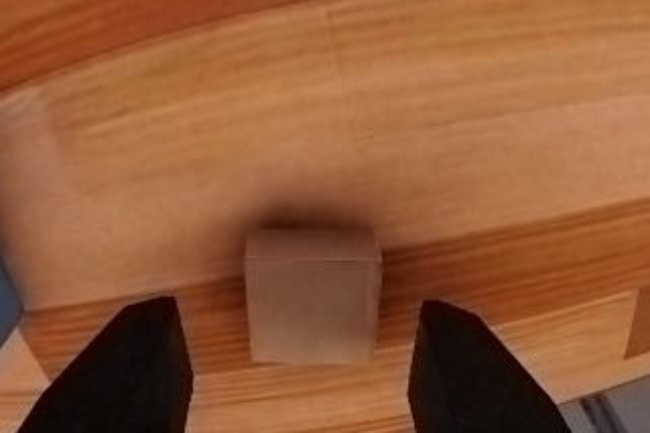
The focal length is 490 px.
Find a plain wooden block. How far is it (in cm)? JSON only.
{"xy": [328, 299], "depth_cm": 10.7}
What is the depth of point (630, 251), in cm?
12.0
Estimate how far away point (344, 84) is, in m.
0.101
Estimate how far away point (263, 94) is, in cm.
10.2
